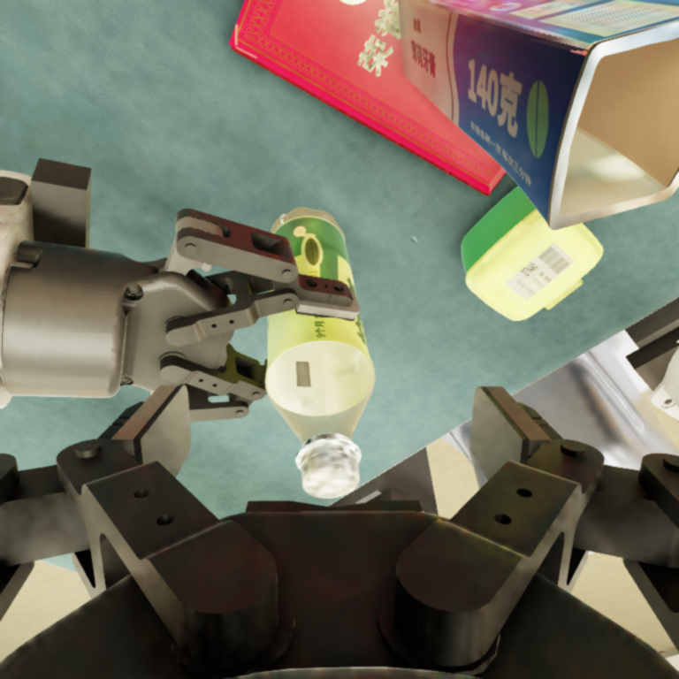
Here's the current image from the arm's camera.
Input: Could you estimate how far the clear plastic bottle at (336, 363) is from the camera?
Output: ~254 mm
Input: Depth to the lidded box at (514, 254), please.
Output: ~365 mm
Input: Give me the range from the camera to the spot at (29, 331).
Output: ~210 mm
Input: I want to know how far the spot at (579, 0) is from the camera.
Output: ~175 mm
